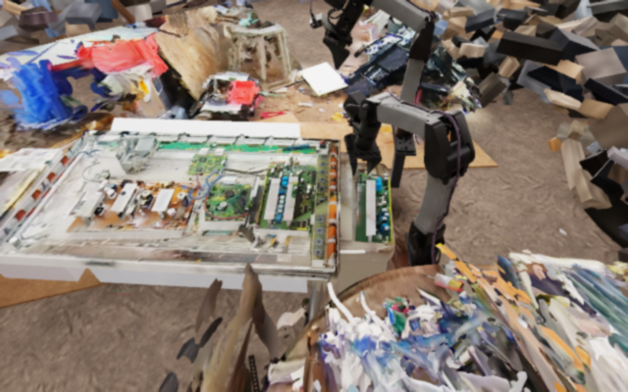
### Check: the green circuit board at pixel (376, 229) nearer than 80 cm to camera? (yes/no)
no

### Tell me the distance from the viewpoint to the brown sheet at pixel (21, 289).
133.3 cm from the camera.

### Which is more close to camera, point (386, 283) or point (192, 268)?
Point (386, 283), I think.

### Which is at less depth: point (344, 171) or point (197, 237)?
Point (197, 237), by the look of it.

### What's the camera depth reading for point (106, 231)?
Roughly 109.5 cm.

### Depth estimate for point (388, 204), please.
121.9 cm, roughly.

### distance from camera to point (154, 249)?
That's 107.1 cm.

